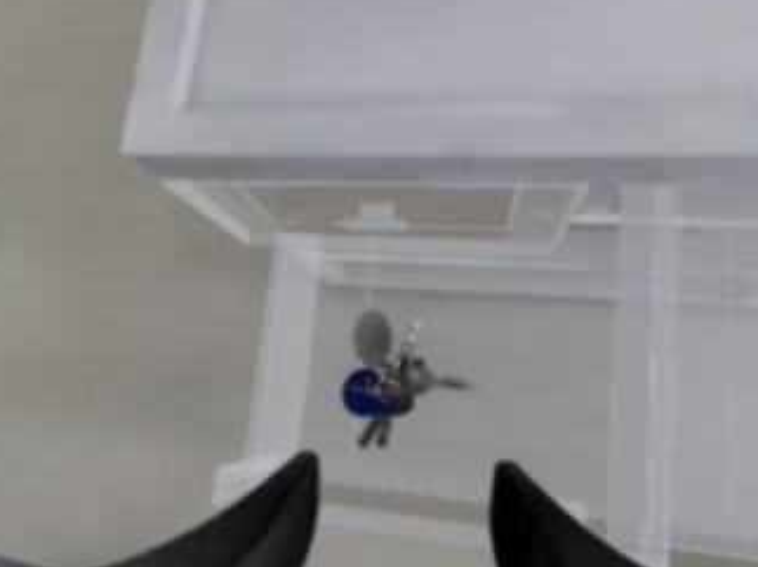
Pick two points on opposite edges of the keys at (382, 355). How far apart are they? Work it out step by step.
Real size ≈ 7.0 cm
Edges: (359, 317), (413, 406)
Size in the image = √((413 - 359)² + (406 - 317)²) = 104 px
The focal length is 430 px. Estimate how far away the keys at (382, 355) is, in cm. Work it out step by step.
Depth = focal length · real size / size in the image = 430 · 7.0 / 104 = 28.9 cm
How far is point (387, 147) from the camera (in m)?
0.143
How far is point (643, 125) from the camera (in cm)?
13.0
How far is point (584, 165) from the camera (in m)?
0.138
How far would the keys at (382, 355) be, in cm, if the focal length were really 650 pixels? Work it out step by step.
Depth = focal length · real size / size in the image = 650 · 7.0 / 104 = 43.8 cm
